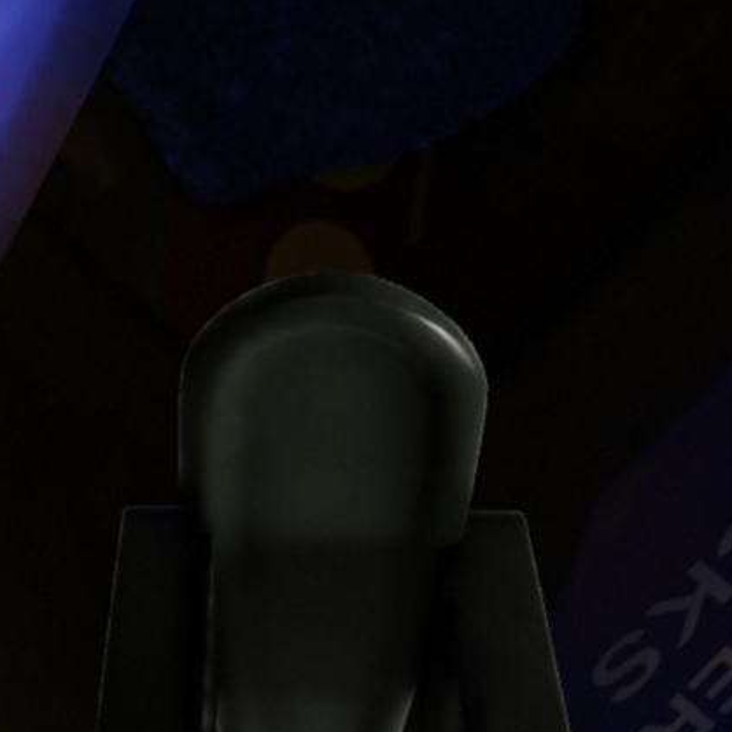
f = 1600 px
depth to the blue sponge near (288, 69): 39.5 cm
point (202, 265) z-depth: 44.3 cm
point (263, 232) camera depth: 43.6 cm
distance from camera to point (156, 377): 44.2 cm
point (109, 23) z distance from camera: 30.4 cm
